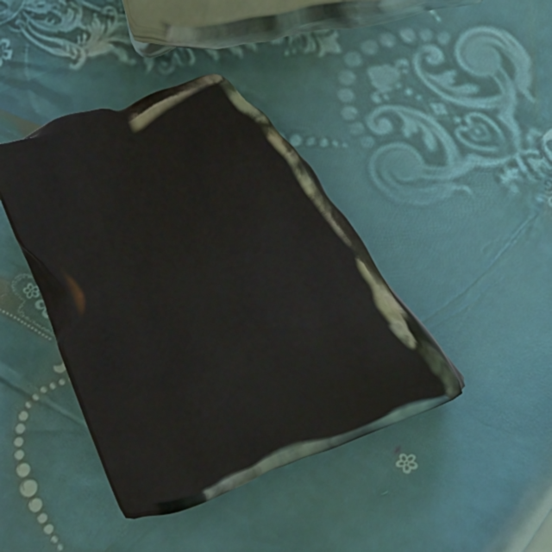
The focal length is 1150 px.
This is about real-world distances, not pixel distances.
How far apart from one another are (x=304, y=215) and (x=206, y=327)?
0.131 m

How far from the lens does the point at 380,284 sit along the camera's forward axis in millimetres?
994

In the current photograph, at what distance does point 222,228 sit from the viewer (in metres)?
0.998

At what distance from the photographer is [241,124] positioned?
101.4 centimetres

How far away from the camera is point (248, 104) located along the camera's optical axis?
40.21 inches

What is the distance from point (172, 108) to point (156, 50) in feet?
0.359

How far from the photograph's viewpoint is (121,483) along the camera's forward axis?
94.9 cm

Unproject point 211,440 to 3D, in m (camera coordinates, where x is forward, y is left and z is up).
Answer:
(0.968, 0.054, -0.138)

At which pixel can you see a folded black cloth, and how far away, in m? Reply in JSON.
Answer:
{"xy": [194, 219], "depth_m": 0.995}

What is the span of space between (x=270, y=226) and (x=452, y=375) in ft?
0.670

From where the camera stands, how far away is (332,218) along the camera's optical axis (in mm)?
1008

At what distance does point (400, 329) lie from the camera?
98.5 centimetres

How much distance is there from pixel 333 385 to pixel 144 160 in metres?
0.254

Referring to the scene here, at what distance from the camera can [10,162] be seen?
3.208 feet

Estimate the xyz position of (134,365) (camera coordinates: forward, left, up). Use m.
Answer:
(0.968, 0.119, -0.075)
